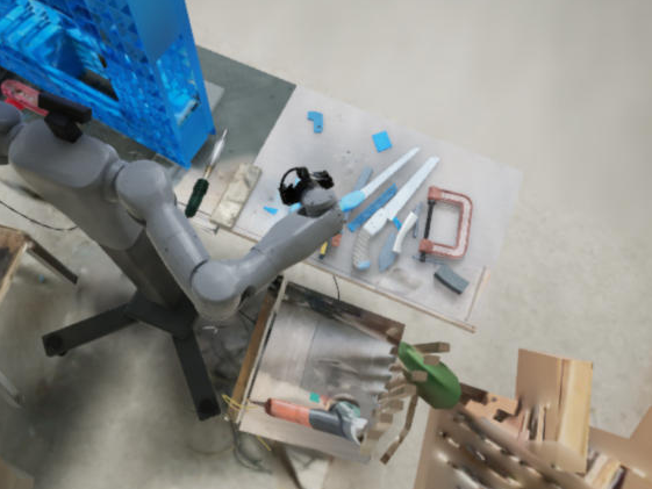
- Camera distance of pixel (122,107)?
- 1.56 metres.
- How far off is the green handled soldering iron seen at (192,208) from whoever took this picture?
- 1.64 metres.
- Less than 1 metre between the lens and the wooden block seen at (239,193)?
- Nope.
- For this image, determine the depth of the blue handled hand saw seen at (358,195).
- 1.68 metres.
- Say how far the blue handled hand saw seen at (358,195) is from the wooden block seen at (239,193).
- 0.37 metres.
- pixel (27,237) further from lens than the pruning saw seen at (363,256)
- Yep.
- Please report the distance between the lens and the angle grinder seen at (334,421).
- 1.72 metres.
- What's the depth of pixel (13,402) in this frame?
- 2.15 metres.
